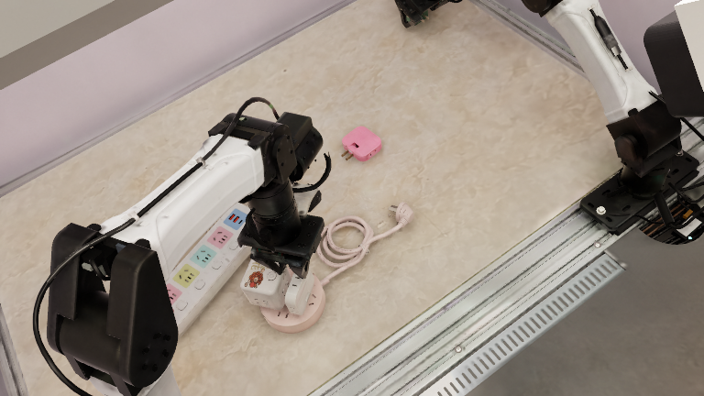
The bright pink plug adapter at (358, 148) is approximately 8cm in width.
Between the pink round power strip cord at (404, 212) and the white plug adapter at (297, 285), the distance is 22cm.
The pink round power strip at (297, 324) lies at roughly 88cm from the camera.
